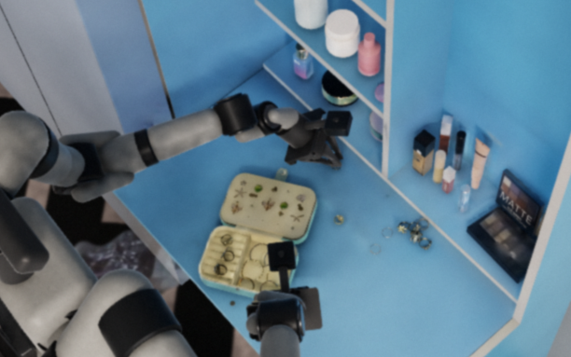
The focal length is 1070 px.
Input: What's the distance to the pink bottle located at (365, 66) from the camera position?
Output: approx. 1.80 meters
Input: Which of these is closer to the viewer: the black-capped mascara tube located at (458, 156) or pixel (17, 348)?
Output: pixel (17, 348)
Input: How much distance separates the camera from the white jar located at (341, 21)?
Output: approx. 1.80 meters
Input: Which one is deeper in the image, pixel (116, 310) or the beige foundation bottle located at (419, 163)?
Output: the beige foundation bottle located at (419, 163)
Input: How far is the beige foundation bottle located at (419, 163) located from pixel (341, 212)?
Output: approx. 0.17 meters
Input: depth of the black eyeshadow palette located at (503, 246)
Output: approx. 1.85 meters
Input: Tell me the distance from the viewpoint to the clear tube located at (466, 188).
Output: approx. 1.85 meters
